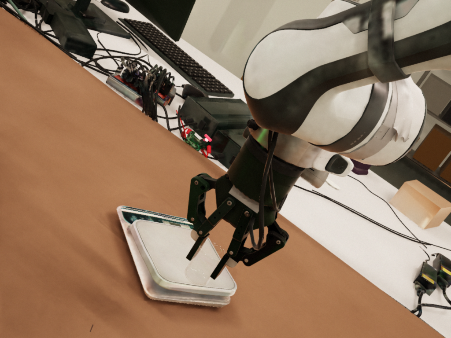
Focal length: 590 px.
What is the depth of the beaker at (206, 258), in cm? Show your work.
Physical span ≈ 5.9 cm
Edges: (192, 283), (216, 243)
Span in the image = √((216 - 192)² + (283 - 243)²) = 47 px
Depth = focal length × physical span / span in the image = 590 × 5.9 / 47 = 74.1 cm
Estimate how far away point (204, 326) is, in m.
0.85
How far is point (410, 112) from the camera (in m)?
0.54
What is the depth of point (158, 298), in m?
0.83
